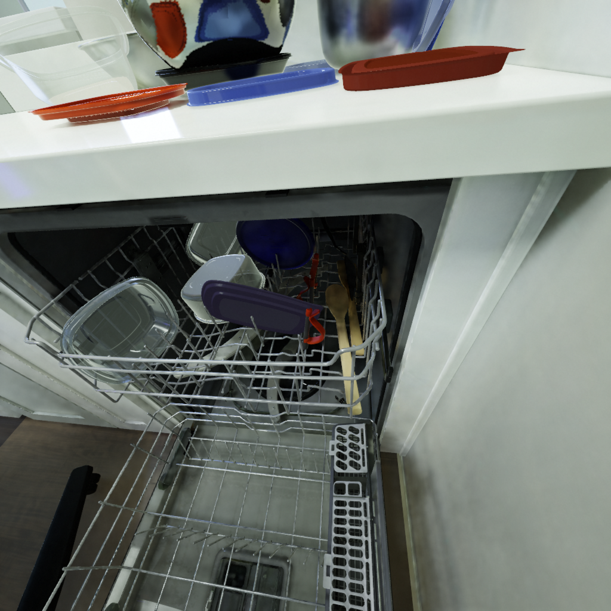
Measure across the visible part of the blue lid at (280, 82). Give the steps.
True size ~ 16.7 cm
Edges: (188, 98), (335, 74)
Apparent size = sqrt((335 - 188)**2 + (98 - 74)**2) = 149 px
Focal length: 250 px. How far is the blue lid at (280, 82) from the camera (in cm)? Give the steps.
Distance from the camera = focal length * true size / apparent size = 250 * 16.7 / 149 = 28.0 cm
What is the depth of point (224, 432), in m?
0.775
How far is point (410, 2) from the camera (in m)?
0.343
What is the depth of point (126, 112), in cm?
30.7
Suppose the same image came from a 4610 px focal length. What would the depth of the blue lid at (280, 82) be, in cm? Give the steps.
Distance from the camera = focal length * true size / apparent size = 4610 * 16.7 / 149 = 516.7 cm
